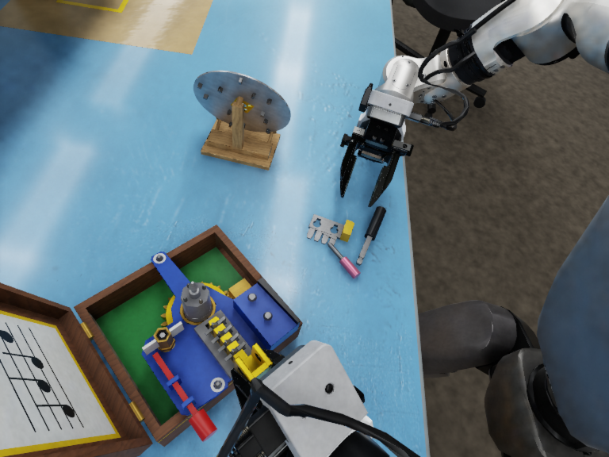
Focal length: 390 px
How far off is the comb at (342,231) from the disc at (225,88)? Answer: about 9.2 in
Need to know the nearer one: the easel at (235,141) or point (484,416). Answer: the easel at (235,141)
Which is the more faraway one, the grey cylinder at (197,309) or point (24,351)? Answer: the grey cylinder at (197,309)
Please estimate how far the grey cylinder at (197,309) lies from the easel at (235,141). Answer: about 10.7 in
Need depth of the disc at (225,88) from the camera. Answer: about 19.5 in
Estimate depth: point (179,436). Answer: about 14.4 in
Tell me the distance from the viewpoint to point (443,266). Answer: about 57.6 in
I want to know how far point (492,353) is from the camera. Answer: about 21.4 in
